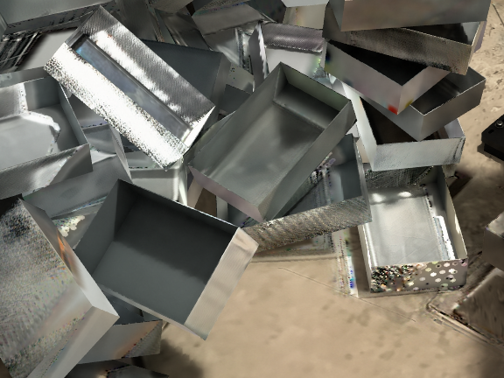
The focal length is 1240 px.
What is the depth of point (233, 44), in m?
1.885
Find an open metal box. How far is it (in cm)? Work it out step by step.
Position in the image: (168, 264)
Opposite edges: (137, 306), (187, 205)
Apparent size = sqrt((187 - 137)**2 + (306 - 205)**2) = 113 px
True size ~ 13.5 cm
Distance = focal length * true size / apparent size = 1240 * 13.5 / 113 = 148.1 cm
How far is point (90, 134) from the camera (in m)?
1.589
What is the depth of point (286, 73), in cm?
176.1
